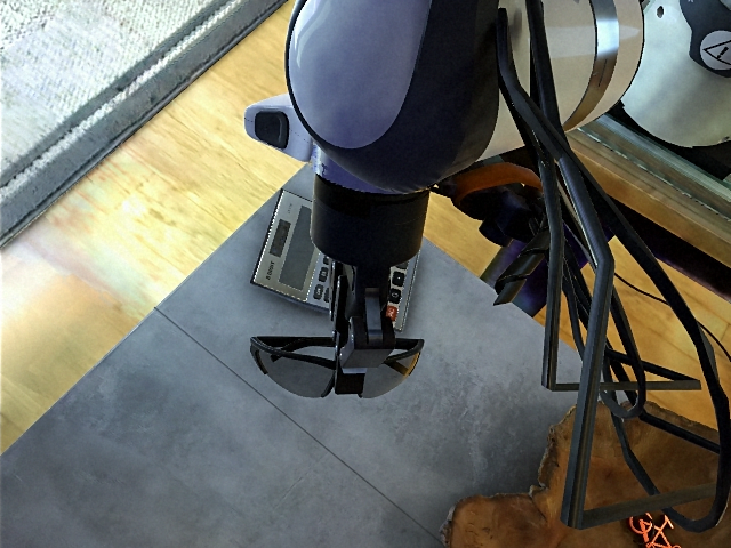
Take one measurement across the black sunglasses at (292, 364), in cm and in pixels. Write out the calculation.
True size: about 4.4 cm
Edges: (292, 392), (293, 336)
Apparent size = sqrt((293 - 292)^2 + (392 - 336)^2) = 56 px
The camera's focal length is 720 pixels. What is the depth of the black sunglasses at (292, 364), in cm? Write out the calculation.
Depth = focal length * true size / apparent size = 720 * 4.4 / 56 = 56.6 cm
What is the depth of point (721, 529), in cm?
60.5
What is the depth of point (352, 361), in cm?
47.8
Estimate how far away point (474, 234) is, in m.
1.618
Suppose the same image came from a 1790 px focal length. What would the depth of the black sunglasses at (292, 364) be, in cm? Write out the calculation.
Depth = focal length * true size / apparent size = 1790 * 4.4 / 56 = 140.6 cm
